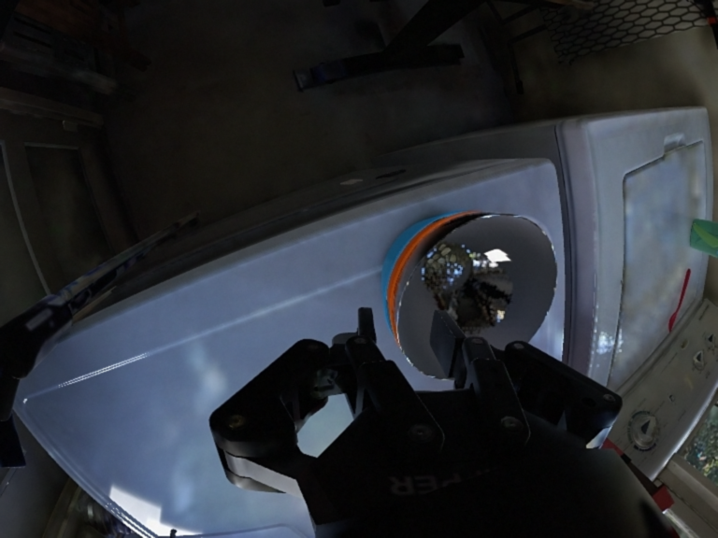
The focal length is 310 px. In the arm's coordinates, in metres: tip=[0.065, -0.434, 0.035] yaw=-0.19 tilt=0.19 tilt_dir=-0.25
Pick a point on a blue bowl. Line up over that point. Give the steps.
Blue bowl: pixel (395, 249)
Spot straight below the gripper: (397, 320)
Offset right in the picture ≈ 0.012 m
Offset up in the picture ≈ 0.031 m
Picture right, in the arm's axes = (cos(yaw), sin(yaw)) = (cos(-0.19), sin(-0.19)) = (0.982, -0.189)
Picture up, in the arm's axes = (-sin(yaw), cos(yaw)) = (0.189, 0.982)
Move = offset right · picture right + offset up · picture up = 0.012 · (0.982, -0.189) + 0.031 · (0.189, 0.982) = (0.018, 0.028) m
New position = tip + move = (0.065, -0.434) + (0.018, 0.028) = (0.083, -0.406) m
Length of the move = √(0.018² + 0.028²) = 0.033 m
Lined up to begin with (within 0.02 m)? 0.033 ≥ 0.02, so no
